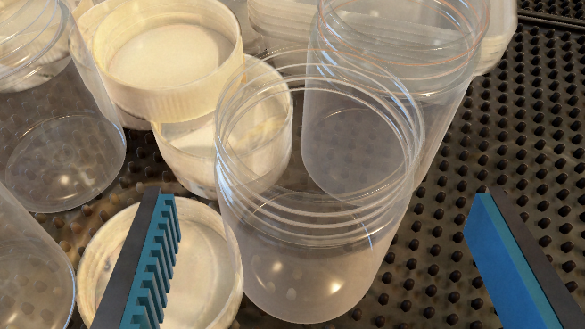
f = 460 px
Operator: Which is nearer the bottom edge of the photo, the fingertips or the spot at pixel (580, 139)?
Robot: the fingertips
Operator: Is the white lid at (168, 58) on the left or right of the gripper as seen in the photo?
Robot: left
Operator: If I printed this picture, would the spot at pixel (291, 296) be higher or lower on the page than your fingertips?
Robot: lower
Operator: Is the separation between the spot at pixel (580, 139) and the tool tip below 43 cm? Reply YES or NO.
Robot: YES
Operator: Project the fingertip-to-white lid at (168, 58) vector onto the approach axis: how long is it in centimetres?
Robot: 10.0
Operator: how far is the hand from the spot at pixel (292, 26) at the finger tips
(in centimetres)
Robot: 11.6
